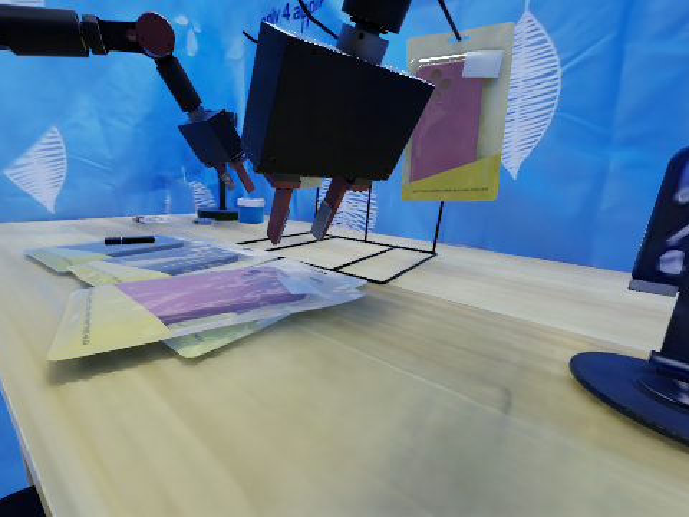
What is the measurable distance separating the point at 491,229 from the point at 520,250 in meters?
0.058

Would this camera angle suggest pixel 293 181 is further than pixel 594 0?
No

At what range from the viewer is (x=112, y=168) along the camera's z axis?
2.002 ft

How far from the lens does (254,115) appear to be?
21.7 centimetres

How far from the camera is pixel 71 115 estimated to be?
21.28 inches

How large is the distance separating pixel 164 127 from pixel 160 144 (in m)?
0.042

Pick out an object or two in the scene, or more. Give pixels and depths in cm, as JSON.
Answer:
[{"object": "pink phone case packet", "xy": [167, 305], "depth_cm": 19.8}]

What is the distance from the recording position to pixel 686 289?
19.4 cm

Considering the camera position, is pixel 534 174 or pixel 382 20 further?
pixel 534 174

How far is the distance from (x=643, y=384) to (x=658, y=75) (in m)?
0.484

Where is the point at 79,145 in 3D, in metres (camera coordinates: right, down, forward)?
(-0.543, -0.230, 0.557)

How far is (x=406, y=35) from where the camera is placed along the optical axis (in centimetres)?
60.1

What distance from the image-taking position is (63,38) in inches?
15.38

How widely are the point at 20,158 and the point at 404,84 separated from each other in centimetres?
70.1

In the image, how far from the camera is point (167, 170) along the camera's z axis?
728 mm

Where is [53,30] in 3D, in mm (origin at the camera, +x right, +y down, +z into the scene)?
(-412, -321, 382)

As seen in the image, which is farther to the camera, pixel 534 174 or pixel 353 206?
pixel 353 206

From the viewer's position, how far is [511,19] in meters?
0.530
